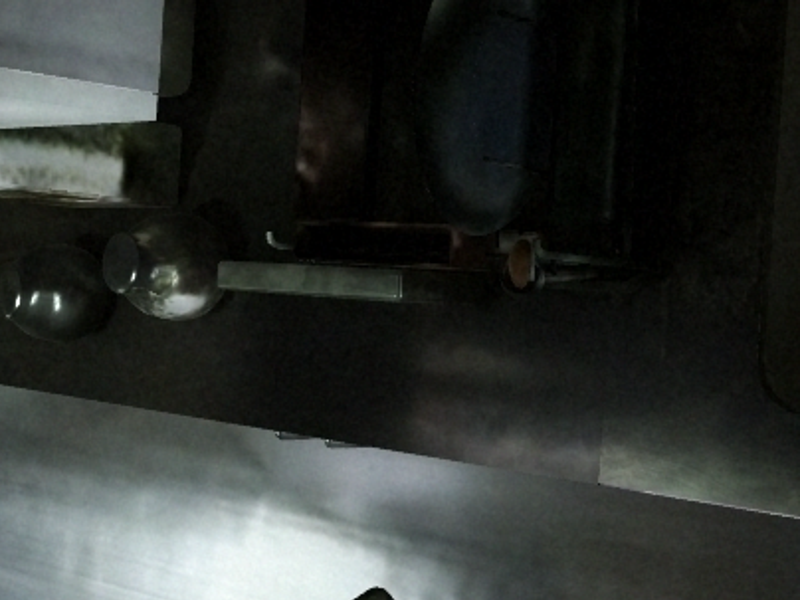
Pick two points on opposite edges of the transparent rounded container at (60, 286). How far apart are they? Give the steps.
True size ≈ 11.8 cm
Edge pixels: (48, 245), (48, 340)
Size in the image = 340 - 245 = 95 px
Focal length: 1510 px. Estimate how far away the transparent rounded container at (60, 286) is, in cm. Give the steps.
Depth = focal length · true size / size in the image = 1510 · 11.8 / 95 = 187.6 cm
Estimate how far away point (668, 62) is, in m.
1.306
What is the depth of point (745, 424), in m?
1.264
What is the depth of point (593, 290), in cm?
135.7
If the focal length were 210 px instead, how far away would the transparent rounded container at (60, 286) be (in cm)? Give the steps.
Depth = focal length · true size / size in the image = 210 · 11.8 / 95 = 26.1 cm
